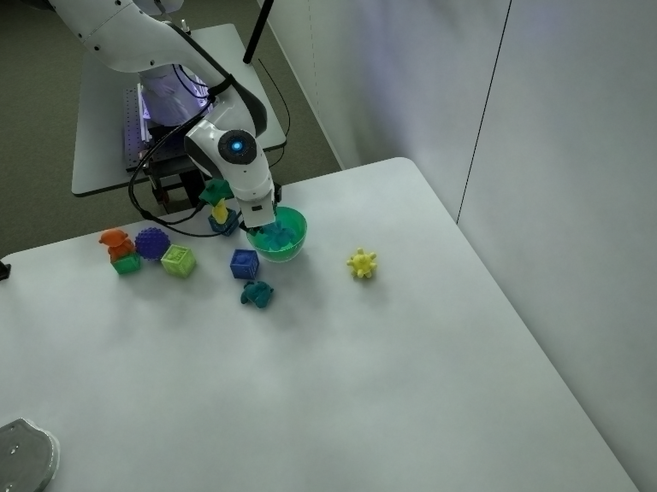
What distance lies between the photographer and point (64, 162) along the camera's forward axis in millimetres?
2462

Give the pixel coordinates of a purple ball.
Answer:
(158, 243)

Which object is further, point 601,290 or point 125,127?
point 125,127

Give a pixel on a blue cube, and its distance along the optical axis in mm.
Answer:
(240, 266), 1042 mm

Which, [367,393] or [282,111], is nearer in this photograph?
[367,393]

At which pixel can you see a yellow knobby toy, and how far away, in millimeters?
(365,263), 1030 millimeters

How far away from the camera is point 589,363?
31.10 inches

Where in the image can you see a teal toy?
(259, 295)

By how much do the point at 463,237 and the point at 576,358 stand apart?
404 millimetres

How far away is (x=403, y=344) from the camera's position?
3.107ft

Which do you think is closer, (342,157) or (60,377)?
(60,377)

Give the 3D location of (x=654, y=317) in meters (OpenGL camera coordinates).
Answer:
(0.469, -0.103, -0.626)

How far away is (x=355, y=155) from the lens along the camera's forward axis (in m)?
1.993

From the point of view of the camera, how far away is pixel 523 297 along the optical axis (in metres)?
0.943

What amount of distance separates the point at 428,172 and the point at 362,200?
0.690ft

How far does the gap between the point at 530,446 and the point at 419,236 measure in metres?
0.539

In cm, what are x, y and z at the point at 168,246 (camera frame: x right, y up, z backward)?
(-41.2, -0.1, -111.7)

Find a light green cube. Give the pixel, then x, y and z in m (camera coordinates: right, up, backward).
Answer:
(184, 257), at (-0.355, -0.028, -1.069)

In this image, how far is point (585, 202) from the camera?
0.695 metres

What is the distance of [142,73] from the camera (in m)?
1.146

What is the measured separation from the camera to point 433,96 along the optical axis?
110.3 centimetres

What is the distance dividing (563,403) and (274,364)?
23.00 inches
